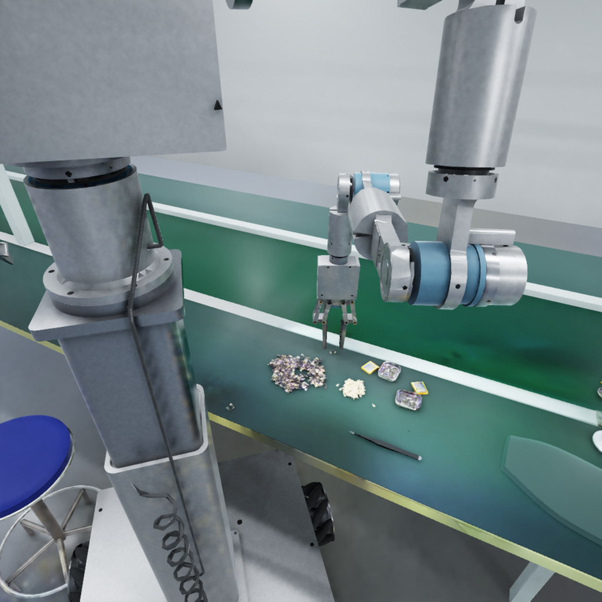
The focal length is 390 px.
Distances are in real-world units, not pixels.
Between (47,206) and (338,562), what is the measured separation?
1315 mm

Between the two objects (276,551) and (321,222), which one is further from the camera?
(321,222)

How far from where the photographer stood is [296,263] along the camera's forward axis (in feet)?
4.303

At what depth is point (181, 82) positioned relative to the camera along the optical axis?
0.946 feet

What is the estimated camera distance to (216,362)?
0.882 m

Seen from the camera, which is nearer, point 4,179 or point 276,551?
point 276,551

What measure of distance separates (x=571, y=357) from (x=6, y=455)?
1422 mm

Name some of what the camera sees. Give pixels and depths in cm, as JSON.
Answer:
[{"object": "stool", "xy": [40, 437], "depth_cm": 104.1}, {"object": "flat translucent sheet", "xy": [565, 490], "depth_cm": 62.7}, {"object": "electronic module", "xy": [412, 401], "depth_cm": 78.0}, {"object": "white rail", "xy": [579, 412], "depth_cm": 76.9}]

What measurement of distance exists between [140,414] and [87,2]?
422mm

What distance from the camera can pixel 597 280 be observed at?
1.192 m

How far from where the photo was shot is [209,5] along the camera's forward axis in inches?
10.57

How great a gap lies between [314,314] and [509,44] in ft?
1.988

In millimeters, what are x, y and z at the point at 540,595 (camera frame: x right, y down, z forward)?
(715, 879, 1164)

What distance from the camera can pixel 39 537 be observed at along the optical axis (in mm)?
1290

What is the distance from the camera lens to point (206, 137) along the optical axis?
0.313m

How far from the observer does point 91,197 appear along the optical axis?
354 millimetres

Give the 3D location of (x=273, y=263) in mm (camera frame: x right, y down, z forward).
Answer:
(-92, -125, 1307)

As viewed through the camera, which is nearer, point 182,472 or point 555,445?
point 182,472
